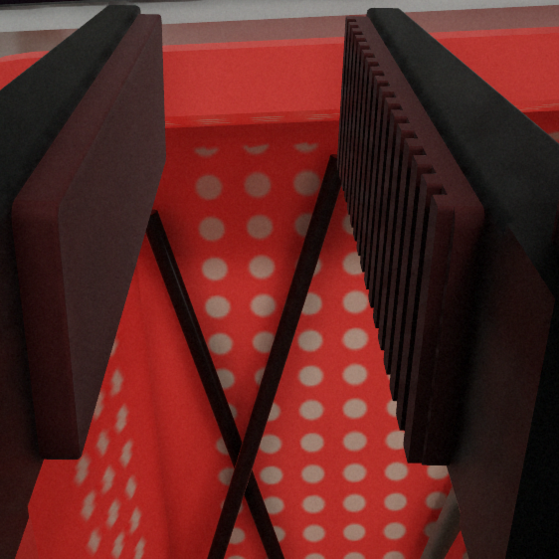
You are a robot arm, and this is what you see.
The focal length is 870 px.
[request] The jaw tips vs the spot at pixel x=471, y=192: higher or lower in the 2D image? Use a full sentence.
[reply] The jaw tips are higher in the 2D image.
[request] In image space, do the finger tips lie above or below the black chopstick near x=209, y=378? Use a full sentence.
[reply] In the frame, the finger tips are above the black chopstick near x=209, y=378.
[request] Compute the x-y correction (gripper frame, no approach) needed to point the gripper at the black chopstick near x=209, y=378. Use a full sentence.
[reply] Move the gripper 1.3 centimeters to the left and 11.3 centimeters down.
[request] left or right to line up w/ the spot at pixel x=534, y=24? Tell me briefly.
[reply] right
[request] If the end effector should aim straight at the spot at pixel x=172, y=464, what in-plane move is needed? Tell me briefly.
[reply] Translate 2.6 centimeters to the left and 14.9 centimeters down.
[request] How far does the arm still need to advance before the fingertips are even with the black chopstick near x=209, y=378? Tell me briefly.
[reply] Approx. 10.0 centimeters.
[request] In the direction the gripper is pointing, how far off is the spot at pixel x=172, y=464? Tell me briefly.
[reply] The spot at pixel x=172, y=464: 10.4 centimeters.
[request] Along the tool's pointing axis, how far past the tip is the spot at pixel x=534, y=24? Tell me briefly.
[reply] Approx. 8.9 centimeters.
